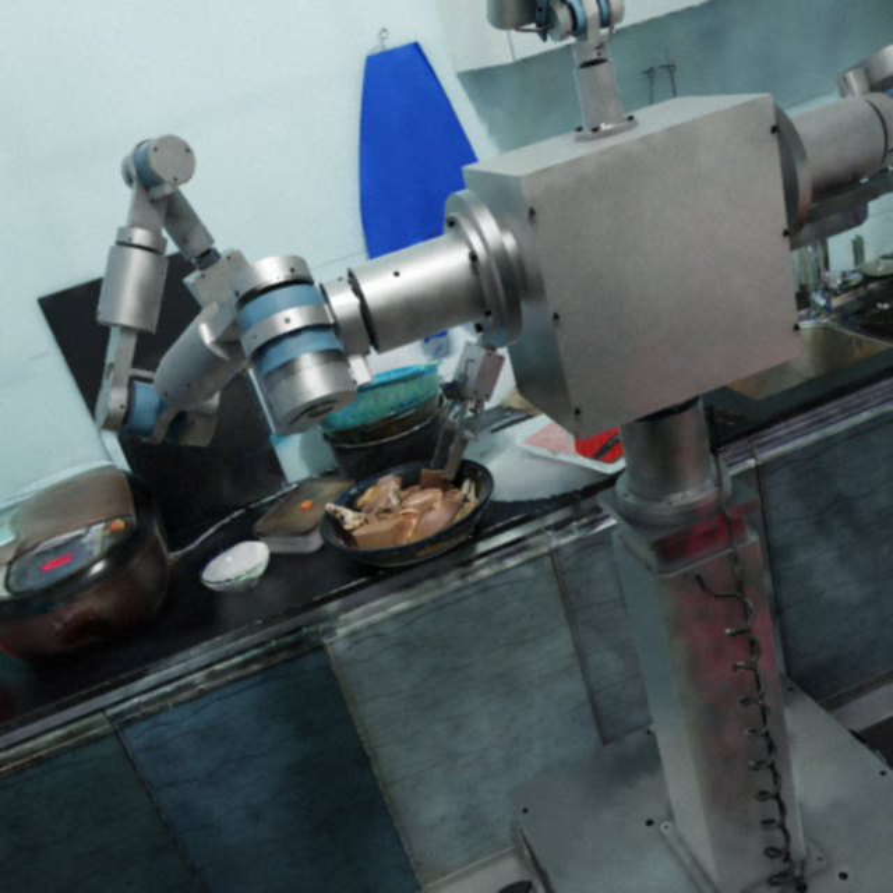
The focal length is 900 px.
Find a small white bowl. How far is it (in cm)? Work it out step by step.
Pixel: (251, 553)
Edge pixels: (201, 579), (266, 546)
Size in pixels = sqrt((266 - 201)^2 + (579 - 546)^2) = 73 px
Real size ≈ 11.7 cm
Depth = focal length * real size / size in pixels = 900 * 11.7 / 73 = 144.2 cm
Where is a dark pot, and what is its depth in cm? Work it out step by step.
Pixel: (406, 415)
Edge pixels: (333, 438), (439, 397)
Size in pixels = sqrt((439 - 333)^2 + (438 - 397)^2) = 114 px
Real size ≈ 20.6 cm
Depth = focal length * real size / size in pixels = 900 * 20.6 / 114 = 162.6 cm
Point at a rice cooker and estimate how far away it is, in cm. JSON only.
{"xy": [113, 578], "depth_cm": 138.5}
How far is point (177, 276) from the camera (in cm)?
163.1
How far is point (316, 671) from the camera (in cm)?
145.2
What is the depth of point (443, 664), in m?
1.519
